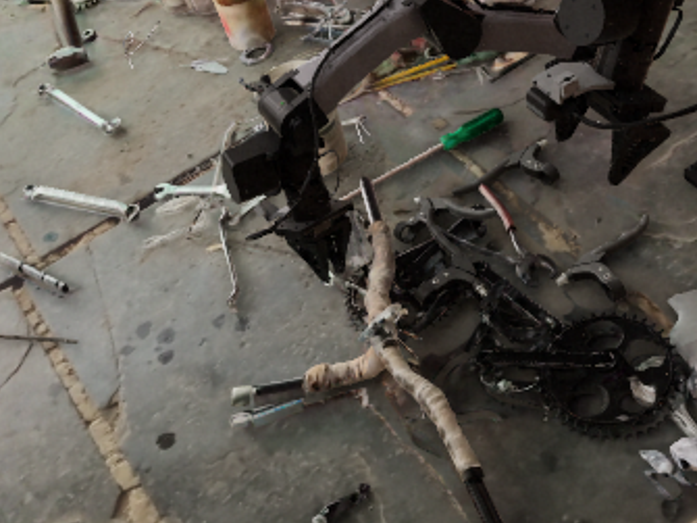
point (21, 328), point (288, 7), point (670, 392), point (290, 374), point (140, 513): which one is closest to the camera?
point (670, 392)

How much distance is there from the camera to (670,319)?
4.617ft

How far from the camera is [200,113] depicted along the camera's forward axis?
1.95 m

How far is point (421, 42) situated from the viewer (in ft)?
6.28

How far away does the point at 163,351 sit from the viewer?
5.202ft

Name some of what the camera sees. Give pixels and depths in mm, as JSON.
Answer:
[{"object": "handlebar", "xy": [390, 359], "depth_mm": 1377}]

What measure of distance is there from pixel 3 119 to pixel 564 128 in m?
1.23

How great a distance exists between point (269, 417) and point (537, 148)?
1.915ft

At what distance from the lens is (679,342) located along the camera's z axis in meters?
1.36

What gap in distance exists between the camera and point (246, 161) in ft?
4.75

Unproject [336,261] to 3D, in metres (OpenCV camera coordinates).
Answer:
(-0.018, 0.000, 1.574)

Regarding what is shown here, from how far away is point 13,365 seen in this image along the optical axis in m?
1.64

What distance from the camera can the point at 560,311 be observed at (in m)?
1.46

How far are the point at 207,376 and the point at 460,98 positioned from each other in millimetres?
635

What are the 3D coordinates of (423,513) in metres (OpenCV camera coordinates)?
(0.090, 0.301, 1.304)

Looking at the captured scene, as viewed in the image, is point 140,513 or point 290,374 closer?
point 140,513

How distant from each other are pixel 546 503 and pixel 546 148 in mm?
614

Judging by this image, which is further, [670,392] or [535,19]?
[535,19]
